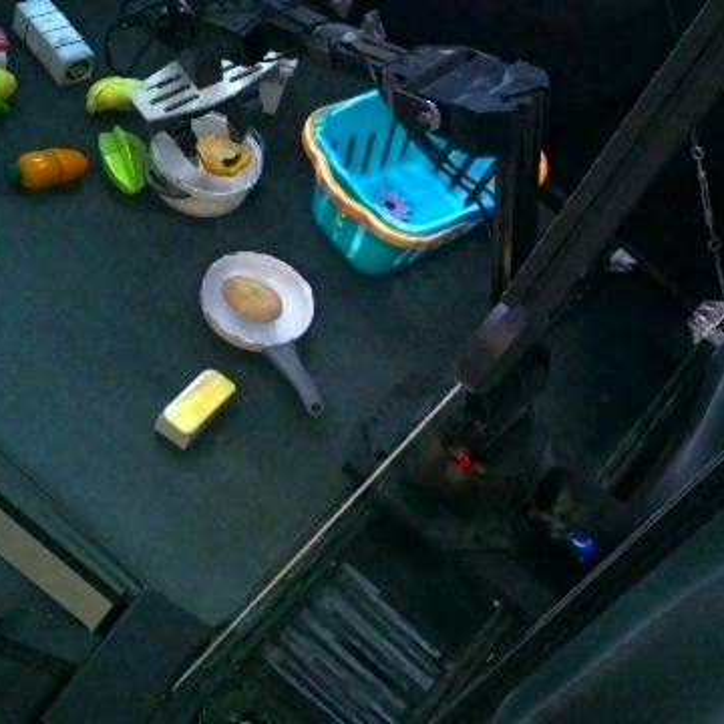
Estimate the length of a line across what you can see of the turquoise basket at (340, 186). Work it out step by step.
True size ≈ 19.4 cm
Edges: (309, 115), (430, 251)
Apparent size = sqrt((430 - 309)^2 + (251 - 115)^2) = 182 px
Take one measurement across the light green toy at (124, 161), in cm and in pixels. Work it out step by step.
True size ≈ 5.0 cm
Edges: (121, 190), (127, 143)
Apparent size = sqrt((127 - 121)^2 + (190 - 143)^2) = 47 px
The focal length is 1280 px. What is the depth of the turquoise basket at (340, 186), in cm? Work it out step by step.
Distance = focal length * true size / apparent size = 1280 * 19.4 / 182 = 136.4 cm
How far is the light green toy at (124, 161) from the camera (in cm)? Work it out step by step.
Distance = focal length * true size / apparent size = 1280 * 5.0 / 47 = 136.2 cm
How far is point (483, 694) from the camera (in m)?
0.924
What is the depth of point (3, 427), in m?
1.163
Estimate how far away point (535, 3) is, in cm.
149.1
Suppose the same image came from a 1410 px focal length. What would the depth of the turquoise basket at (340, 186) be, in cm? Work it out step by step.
Distance = focal length * true size / apparent size = 1410 * 19.4 / 182 = 150.3 cm
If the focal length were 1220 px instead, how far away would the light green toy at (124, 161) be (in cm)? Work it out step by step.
Distance = focal length * true size / apparent size = 1220 * 5.0 / 47 = 129.8 cm
